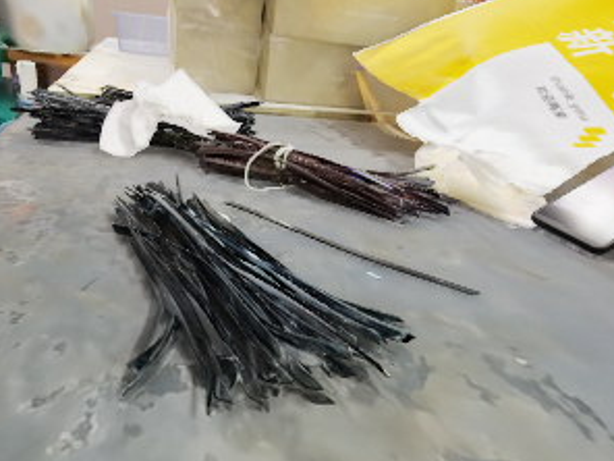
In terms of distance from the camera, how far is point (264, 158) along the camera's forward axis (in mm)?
487

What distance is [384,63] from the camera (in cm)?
72.3

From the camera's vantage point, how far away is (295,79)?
2.671 feet

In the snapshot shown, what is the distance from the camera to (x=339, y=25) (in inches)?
31.49

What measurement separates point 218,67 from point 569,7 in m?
0.50

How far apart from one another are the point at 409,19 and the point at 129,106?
497 mm

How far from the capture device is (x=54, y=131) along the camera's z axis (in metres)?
0.53

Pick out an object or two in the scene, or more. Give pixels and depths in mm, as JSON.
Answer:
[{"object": "white tissue", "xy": [137, 125], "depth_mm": 526}]

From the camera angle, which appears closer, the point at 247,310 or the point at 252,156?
the point at 247,310

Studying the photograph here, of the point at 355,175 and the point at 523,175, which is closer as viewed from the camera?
the point at 355,175

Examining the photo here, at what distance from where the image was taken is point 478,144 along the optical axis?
57.1 cm

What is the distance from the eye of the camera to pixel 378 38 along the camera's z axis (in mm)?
825

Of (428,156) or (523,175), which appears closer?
(523,175)

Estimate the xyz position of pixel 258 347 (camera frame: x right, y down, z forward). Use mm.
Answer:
(-26, 58, 233)

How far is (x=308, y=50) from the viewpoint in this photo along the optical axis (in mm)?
802

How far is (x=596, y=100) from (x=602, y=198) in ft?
0.69

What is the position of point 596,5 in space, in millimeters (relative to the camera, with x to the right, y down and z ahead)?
(370, -290, 735)

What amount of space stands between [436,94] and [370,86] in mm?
238
